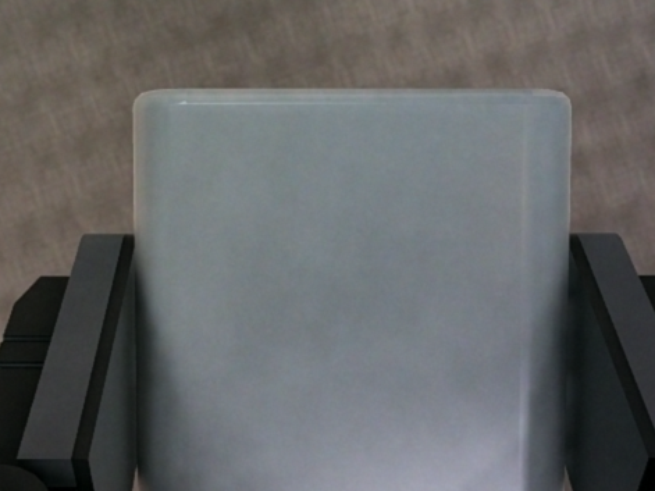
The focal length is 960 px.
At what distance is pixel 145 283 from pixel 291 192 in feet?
0.065

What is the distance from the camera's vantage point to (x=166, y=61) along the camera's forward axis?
7.03 inches

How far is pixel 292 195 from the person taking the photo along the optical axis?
4.22 inches

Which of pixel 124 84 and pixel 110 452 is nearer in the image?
pixel 110 452

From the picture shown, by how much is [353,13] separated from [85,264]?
9.0 centimetres

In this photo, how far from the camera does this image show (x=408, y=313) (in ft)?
0.357

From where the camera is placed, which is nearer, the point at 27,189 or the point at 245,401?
the point at 245,401

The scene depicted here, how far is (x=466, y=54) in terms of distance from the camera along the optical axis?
181 millimetres

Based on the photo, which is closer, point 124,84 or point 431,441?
point 431,441

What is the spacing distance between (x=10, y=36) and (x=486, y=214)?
4.28 inches

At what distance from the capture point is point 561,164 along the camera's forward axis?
11.0 centimetres

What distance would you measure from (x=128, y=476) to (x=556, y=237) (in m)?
0.056

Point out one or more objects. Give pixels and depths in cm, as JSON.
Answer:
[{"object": "white power adapter", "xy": [358, 244], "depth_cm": 10.8}]

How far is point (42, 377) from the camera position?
96 mm

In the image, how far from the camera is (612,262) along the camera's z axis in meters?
0.113

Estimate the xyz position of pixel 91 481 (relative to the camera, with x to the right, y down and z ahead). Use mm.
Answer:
(-22, 22, 90)

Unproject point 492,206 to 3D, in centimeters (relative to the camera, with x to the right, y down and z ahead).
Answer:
(1.8, -0.4, 10.8)

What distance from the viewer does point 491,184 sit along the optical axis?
0.108 meters
